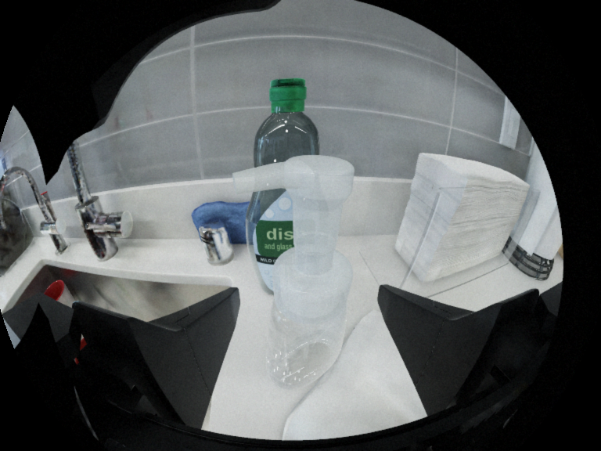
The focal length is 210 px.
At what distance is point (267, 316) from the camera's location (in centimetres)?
22.4

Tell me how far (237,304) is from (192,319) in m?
0.040

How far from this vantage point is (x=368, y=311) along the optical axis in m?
0.230

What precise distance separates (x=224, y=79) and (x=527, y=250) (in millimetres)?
585

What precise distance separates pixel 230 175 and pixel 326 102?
0.573 ft

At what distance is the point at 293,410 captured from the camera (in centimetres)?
13.4

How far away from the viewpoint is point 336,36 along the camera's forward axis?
20.5 centimetres

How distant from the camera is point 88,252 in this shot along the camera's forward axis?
0.288 metres

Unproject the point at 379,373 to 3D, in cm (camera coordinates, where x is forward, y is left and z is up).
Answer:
(16.0, -7.5, -14.0)

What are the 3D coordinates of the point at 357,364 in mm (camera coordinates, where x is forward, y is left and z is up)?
(171, -54, -133)

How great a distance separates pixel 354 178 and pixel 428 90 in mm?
191

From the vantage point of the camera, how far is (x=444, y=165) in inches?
7.90

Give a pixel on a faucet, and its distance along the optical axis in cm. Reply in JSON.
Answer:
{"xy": [75, 167], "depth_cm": 19.6}

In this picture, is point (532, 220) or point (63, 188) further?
point (63, 188)

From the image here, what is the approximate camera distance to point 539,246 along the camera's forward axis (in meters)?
0.221

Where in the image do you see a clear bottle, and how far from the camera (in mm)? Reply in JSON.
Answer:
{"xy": [290, 355], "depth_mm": 113}

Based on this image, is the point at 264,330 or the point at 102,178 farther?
the point at 102,178

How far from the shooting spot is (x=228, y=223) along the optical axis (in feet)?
1.019

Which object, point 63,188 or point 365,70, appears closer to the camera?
point 365,70

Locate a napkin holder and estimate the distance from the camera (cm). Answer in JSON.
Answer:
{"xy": [399, 245], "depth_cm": 21.7}
